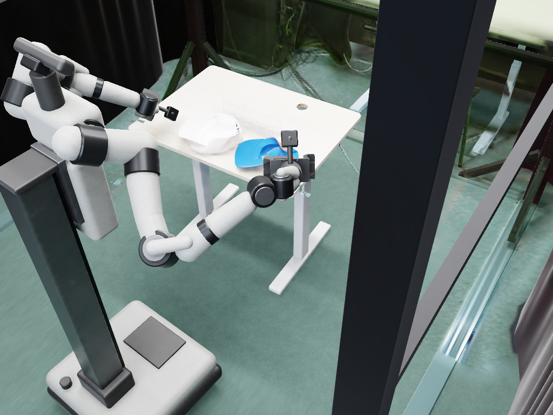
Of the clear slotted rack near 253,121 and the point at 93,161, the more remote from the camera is the clear slotted rack near 253,121.
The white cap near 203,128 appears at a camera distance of 2.38 m.
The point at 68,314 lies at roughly 1.73 m from the camera.
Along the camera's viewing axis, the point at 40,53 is 1.32 m out.
